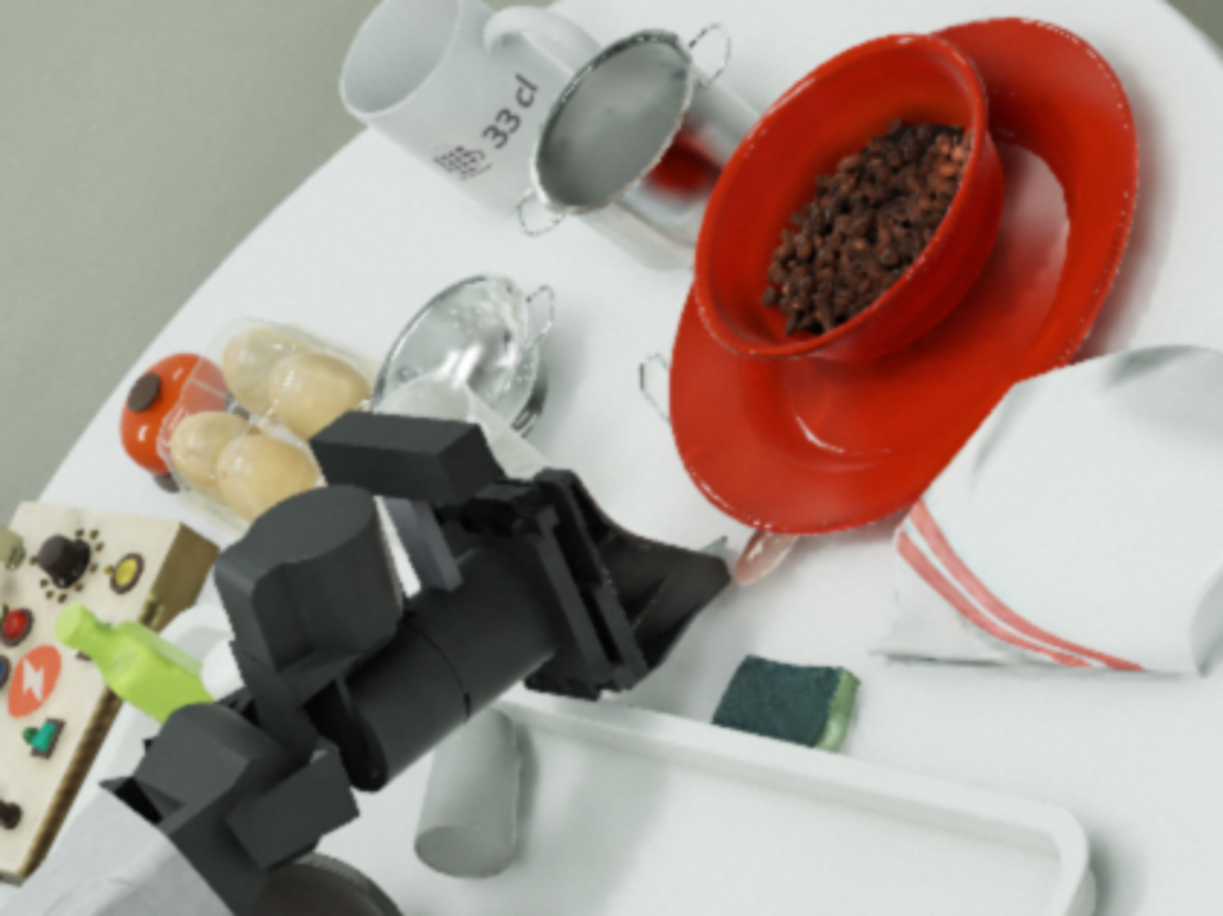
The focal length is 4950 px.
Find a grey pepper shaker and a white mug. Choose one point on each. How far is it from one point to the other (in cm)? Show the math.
Grey pepper shaker: at (465, 781), depth ~ 217.1 cm
White mug: at (436, 73), depth ~ 236.1 cm
Offset across the image ~ 32.6 cm
Depth offset = 236.1 - 217.1 = 19.0 cm
Straight-line distance = sqrt(offset across the image**2 + depth offset**2) = sqrt(32.6**2 + 19.0**2) = 37.7 cm
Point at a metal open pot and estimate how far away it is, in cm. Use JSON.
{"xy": [610, 166], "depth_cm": 234.6}
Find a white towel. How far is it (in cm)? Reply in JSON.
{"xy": [1163, 549], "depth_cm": 193.4}
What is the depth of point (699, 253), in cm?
220.8
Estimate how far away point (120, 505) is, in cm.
255.8
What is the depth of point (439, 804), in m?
2.168
